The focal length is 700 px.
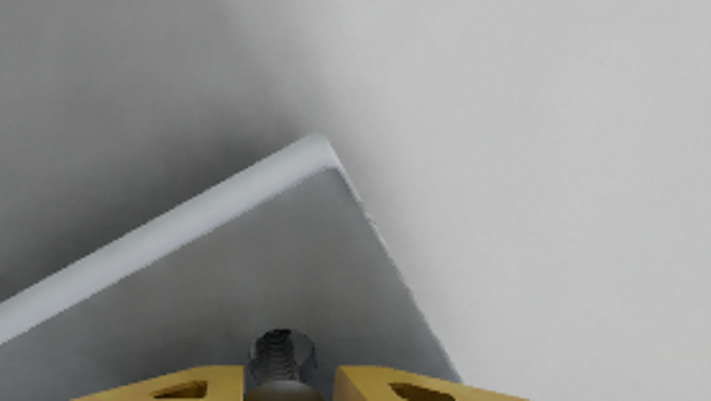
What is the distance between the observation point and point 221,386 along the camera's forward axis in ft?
0.240

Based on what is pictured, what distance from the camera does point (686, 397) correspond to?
6.21 inches

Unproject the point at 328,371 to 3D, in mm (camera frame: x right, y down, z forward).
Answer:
(-4, 21, 94)

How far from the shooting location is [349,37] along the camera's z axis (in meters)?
0.120

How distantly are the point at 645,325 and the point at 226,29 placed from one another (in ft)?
0.319

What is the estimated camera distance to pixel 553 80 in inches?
5.13

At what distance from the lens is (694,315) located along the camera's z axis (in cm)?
15.2

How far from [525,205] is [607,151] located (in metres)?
0.017

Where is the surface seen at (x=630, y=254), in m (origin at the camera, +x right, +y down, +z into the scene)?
(0.049, 0.009, 0.145)

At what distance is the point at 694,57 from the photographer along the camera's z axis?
13.4 cm

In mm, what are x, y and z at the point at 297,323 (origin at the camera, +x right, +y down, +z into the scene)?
(-8, 15, 91)

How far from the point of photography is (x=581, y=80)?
131 mm

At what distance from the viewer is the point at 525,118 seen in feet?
0.432

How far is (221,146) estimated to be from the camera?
0.401 ft
